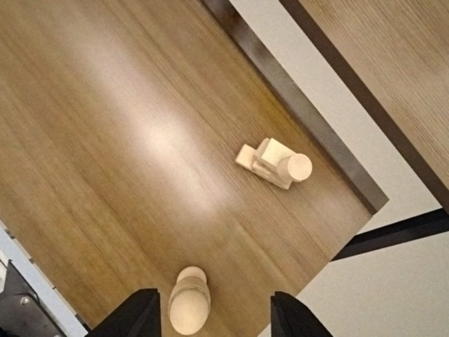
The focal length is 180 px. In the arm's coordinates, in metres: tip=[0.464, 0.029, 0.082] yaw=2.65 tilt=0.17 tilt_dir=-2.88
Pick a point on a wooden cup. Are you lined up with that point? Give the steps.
Wooden cup: at (196, 282)
Spot straight below the gripper: (206, 224)
Error right in the image ~ -0.012 m
Error up in the image ~ -0.055 m
Image right, in the arm's axes = (cos(yaw), sin(yaw)) = (cos(2.65), sin(2.65)) = (-0.882, 0.472)
Image up, in the arm's axes = (-sin(yaw), cos(yaw)) = (-0.472, -0.882)
Move = error right * image right + error up * image up = -0.012 * (-0.882, 0.472) + (-0.055) * (-0.472, -0.882) = (0.037, 0.043) m
Goal = tip + move = (0.464, 0.029) + (0.037, 0.043) = (0.501, 0.072) m
Distance to move = sqrt(0.037**2 + 0.043**2) = 0.057 m
Lined up (within 0.02 m)? 0.057 >= 0.02, so no
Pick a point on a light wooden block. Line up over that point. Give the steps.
Light wooden block: at (270, 173)
Spot straight below the gripper: (206, 224)
Error right in the image ~ 0.089 m
Error up in the image ~ 0.075 m
Image right, in the arm's axes = (cos(yaw), sin(yaw)) = (cos(2.65), sin(2.65)) = (-0.882, 0.472)
Image up, in the arm's axes = (-sin(yaw), cos(yaw)) = (-0.472, -0.882)
Move = error right * image right + error up * image up = 0.089 * (-0.882, 0.472) + 0.075 * (-0.472, -0.882) = (-0.114, -0.024) m
Goal = tip + move = (0.464, 0.029) + (-0.114, -0.024) = (0.350, 0.005) m
Distance to move = sqrt((-0.114)**2 + (-0.024)**2) = 0.116 m
Lined up before the move (within 0.02 m)? 0.116 >= 0.02, so no
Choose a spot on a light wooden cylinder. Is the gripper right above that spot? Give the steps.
Light wooden cylinder: at (301, 164)
Spot straight below the gripper: (206, 224)
Error right in the image ~ 0.102 m
Error up in the image ~ 0.082 m
Image right, in the arm's axes = (cos(yaw), sin(yaw)) = (cos(2.65), sin(2.65)) = (-0.882, 0.472)
Image up, in the arm's axes = (-sin(yaw), cos(yaw)) = (-0.472, -0.882)
Move = error right * image right + error up * image up = 0.102 * (-0.882, 0.472) + 0.082 * (-0.472, -0.882) = (-0.129, -0.024) m
Goal = tip + move = (0.464, 0.029) + (-0.129, -0.024) = (0.335, 0.005) m
Distance to move = sqrt((-0.129)**2 + (-0.024)**2) = 0.131 m
Lined up (within 0.02 m)? 0.131 >= 0.02, so no
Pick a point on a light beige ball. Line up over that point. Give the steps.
Light beige ball: at (181, 312)
Spot straight below the gripper: (206, 224)
Error right in the image ~ -0.027 m
Error up in the image ~ -0.069 m
Image right, in the arm's axes = (cos(yaw), sin(yaw)) = (cos(2.65), sin(2.65)) = (-0.882, 0.472)
Image up, in the arm's axes = (-sin(yaw), cos(yaw)) = (-0.472, -0.882)
Move = error right * image right + error up * image up = -0.027 * (-0.882, 0.472) + (-0.069) * (-0.472, -0.882) = (0.056, 0.048) m
Goal = tip + move = (0.464, 0.029) + (0.056, 0.048) = (0.520, 0.077) m
Distance to move = sqrt(0.056**2 + 0.048**2) = 0.074 m
Lined up before the move (within 0.02 m)? 0.074 >= 0.02, so no
